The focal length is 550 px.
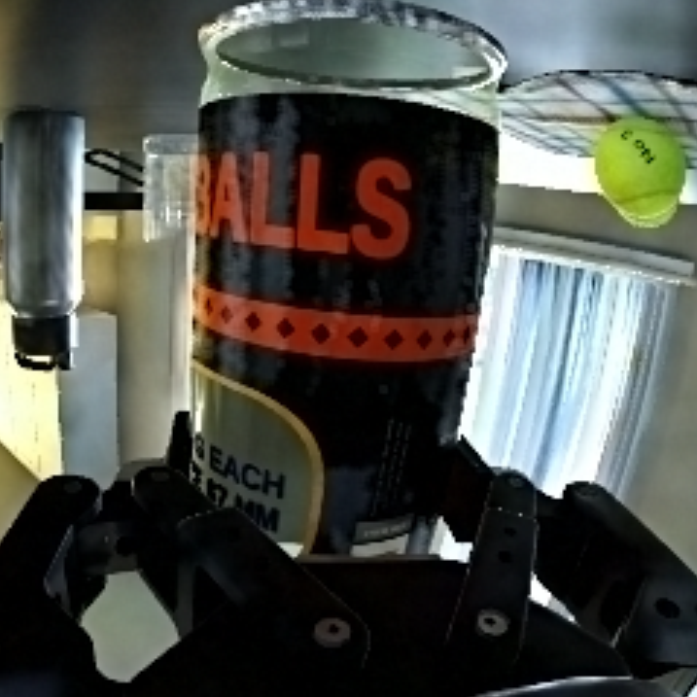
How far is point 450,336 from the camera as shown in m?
0.116

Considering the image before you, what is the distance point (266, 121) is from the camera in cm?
9.9

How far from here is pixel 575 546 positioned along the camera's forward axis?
12.6 centimetres

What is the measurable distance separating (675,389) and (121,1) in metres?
1.286

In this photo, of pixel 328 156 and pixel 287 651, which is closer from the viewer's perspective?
pixel 287 651

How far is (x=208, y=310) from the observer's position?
118mm

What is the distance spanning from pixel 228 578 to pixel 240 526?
0.49 inches

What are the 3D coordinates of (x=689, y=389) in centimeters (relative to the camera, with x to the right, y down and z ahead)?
(79.6, 8.0, 110.4)

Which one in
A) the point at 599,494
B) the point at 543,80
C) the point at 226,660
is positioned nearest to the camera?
the point at 226,660

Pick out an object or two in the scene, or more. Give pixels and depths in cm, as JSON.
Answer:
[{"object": "gray water bottle", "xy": [48, 220], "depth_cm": 45.9}, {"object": "tennis ball", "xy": [645, 156], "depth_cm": 29.8}]

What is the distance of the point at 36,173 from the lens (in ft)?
1.448

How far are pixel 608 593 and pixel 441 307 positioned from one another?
2.99 inches

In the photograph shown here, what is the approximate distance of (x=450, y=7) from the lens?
0.676 ft

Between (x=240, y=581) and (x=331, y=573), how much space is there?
0.067 ft

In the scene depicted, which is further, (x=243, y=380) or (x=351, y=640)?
(x=243, y=380)

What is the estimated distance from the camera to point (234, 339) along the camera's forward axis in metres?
0.113

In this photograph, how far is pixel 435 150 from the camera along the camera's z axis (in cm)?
10.1

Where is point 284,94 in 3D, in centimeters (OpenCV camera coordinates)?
(-1.0, -4.8, 9.6)
